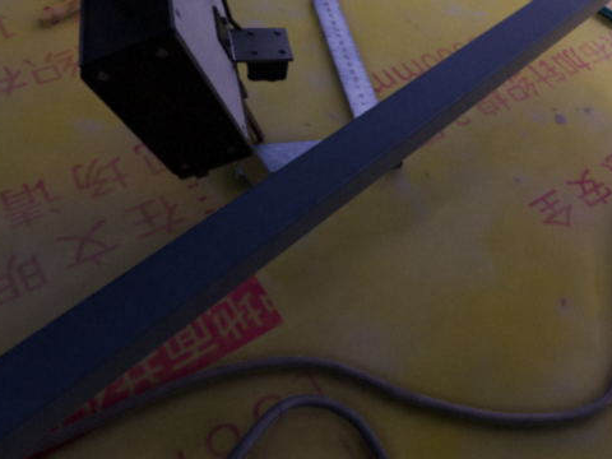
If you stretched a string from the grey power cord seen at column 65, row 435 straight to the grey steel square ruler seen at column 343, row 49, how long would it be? roughly 0.383 m
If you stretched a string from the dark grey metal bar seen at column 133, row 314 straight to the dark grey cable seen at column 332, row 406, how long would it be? roughly 0.130 m
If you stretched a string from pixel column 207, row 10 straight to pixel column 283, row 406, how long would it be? roughly 0.213 m
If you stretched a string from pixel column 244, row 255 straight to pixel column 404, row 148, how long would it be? roughly 0.124 m
